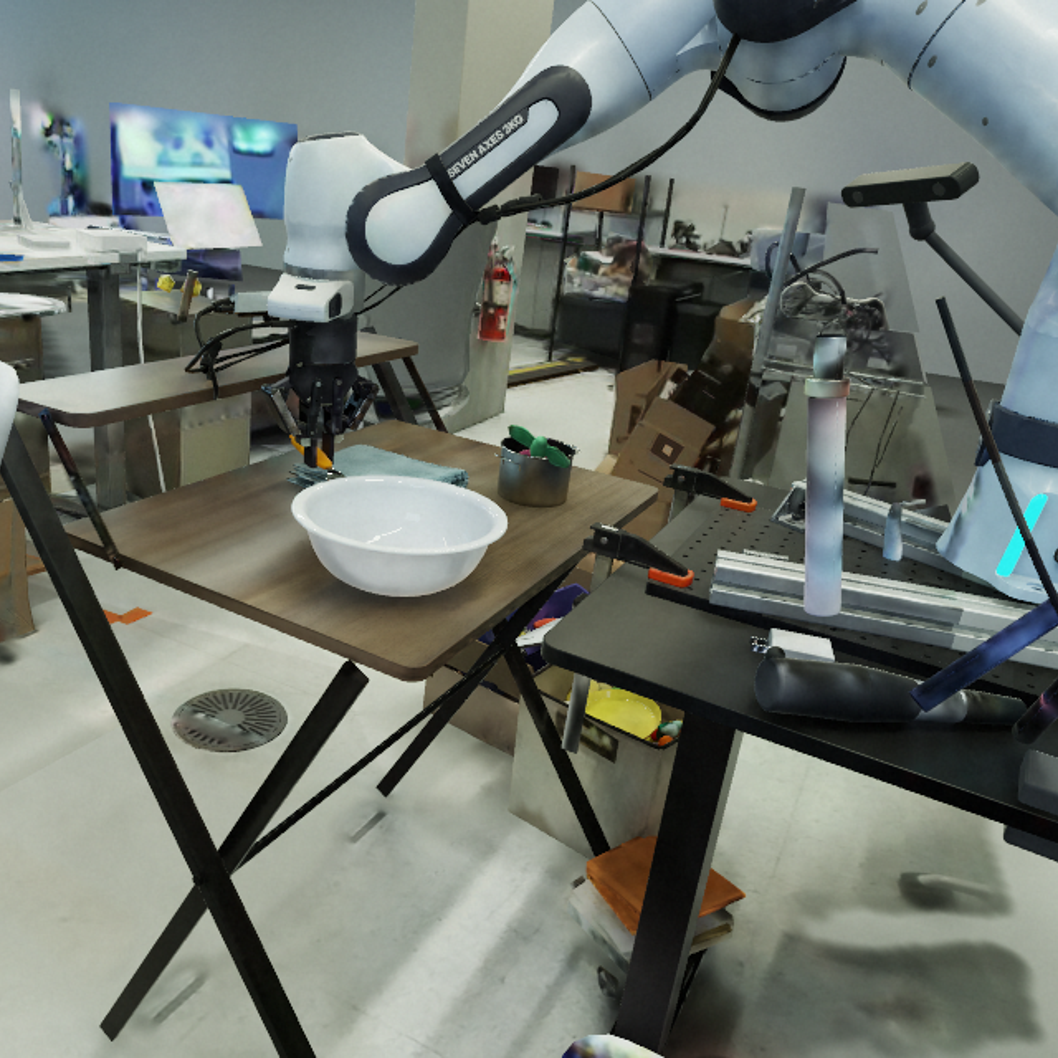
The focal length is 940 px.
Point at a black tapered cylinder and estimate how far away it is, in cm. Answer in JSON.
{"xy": [795, 693], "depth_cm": 67.5}
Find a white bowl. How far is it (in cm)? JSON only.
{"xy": [419, 551], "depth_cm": 82.6}
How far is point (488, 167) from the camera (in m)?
0.86
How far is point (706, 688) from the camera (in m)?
0.73
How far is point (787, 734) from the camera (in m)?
0.69
